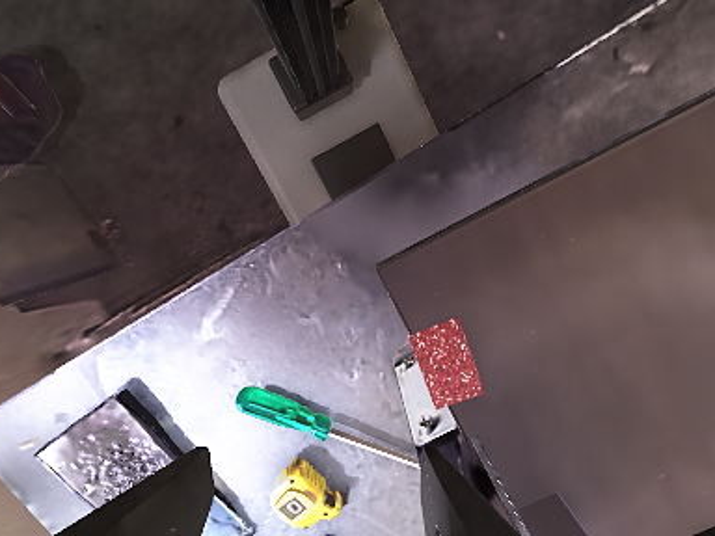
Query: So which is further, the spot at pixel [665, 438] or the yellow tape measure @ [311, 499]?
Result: yellow tape measure @ [311, 499]
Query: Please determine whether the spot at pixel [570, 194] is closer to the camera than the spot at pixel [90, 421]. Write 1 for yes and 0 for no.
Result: 1
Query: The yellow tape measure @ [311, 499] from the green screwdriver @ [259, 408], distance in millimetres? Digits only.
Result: 105
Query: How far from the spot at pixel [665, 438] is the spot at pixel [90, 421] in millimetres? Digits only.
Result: 446
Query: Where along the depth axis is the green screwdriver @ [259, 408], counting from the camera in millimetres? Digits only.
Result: 293
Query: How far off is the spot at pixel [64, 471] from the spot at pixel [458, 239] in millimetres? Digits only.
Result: 430
